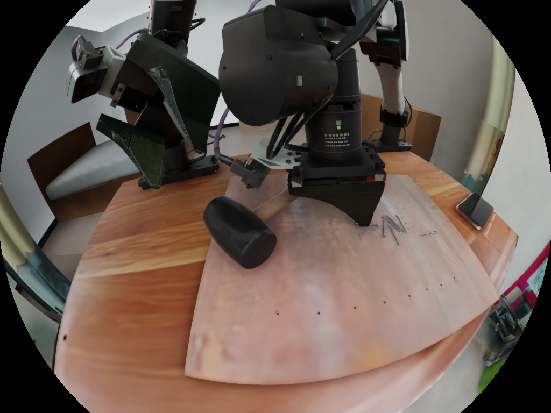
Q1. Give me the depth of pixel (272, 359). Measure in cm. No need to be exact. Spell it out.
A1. Twelve centimetres.

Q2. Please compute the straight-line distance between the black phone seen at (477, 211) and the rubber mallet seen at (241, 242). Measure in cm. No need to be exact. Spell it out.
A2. Forty-seven centimetres.

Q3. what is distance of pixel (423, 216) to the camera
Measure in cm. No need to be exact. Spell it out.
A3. Twenty-five centimetres.

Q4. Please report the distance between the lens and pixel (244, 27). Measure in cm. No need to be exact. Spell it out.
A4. Seven centimetres.

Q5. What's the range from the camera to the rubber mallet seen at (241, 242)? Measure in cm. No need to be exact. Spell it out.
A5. Seventeen centimetres.

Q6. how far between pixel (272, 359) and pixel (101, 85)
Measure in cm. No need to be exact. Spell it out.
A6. Thirty-two centimetres.

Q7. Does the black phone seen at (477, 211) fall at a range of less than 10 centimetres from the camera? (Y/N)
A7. N.

